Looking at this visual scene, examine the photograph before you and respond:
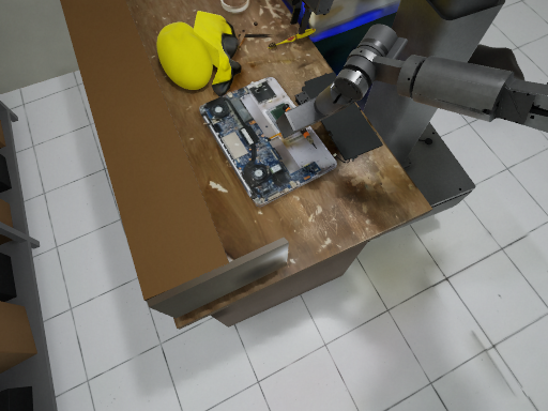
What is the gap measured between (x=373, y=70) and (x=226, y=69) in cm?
49.0

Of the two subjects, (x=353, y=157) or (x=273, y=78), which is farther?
(x=273, y=78)

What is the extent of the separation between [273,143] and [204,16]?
0.483 m

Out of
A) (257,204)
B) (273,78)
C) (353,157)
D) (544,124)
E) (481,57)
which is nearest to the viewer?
(544,124)

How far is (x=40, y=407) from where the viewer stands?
1277mm

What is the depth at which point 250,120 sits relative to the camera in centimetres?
93.6

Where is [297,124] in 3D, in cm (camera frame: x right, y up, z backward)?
(4.7, 16.5, -71.6)

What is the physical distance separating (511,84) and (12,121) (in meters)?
2.267

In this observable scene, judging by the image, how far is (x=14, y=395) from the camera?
120.5 cm

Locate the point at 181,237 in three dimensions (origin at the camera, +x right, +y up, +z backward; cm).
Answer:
(-16.8, -5.7, -63.8)

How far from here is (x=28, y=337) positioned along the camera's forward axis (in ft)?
4.404

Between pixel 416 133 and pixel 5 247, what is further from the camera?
pixel 5 247

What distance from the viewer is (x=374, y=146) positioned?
0.904 m

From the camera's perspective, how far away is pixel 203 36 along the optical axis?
96.5 centimetres

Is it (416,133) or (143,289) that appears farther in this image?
(416,133)

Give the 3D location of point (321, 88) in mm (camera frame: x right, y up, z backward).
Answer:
(133, 328, -983)

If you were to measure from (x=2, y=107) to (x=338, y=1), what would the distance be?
69.40 inches

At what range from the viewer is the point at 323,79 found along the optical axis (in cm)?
99.6

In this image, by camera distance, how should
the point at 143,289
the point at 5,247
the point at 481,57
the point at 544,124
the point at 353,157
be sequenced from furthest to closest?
the point at 481,57, the point at 5,247, the point at 353,157, the point at 143,289, the point at 544,124

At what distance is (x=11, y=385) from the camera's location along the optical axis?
1.306 m

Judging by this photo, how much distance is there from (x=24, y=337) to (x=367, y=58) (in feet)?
4.967

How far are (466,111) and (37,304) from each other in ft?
5.357

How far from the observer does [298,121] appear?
28.20 inches
